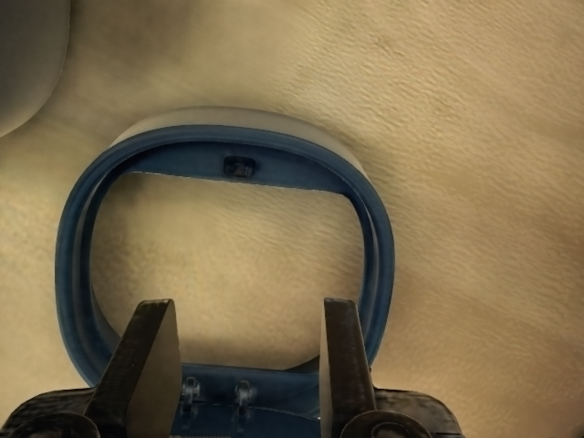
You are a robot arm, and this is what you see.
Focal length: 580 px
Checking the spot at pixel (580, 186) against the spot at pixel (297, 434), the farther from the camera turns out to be the spot at pixel (580, 186).
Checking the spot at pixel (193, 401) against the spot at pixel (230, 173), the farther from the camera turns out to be the spot at pixel (193, 401).
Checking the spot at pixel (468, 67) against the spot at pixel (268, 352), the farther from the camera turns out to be the spot at pixel (268, 352).
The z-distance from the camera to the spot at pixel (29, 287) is 0.275 meters.
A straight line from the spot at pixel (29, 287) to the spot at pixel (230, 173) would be 0.120 meters long.
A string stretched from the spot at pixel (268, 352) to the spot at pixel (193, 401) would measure 0.046 meters.
